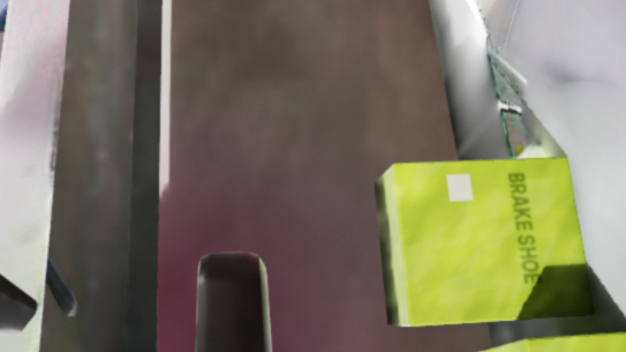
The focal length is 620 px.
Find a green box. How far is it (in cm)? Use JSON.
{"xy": [481, 261], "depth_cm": 45.8}
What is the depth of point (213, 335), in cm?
8.4
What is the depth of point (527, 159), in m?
0.482
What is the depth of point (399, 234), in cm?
46.2
